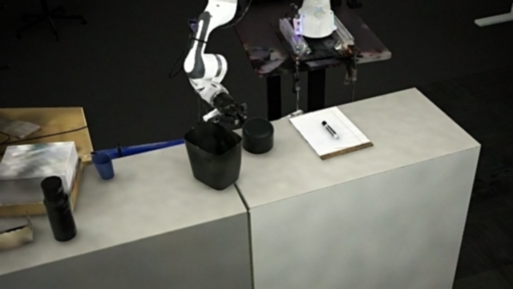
### Determine whether the black bottle is narrower than 0.03 metres.
No.

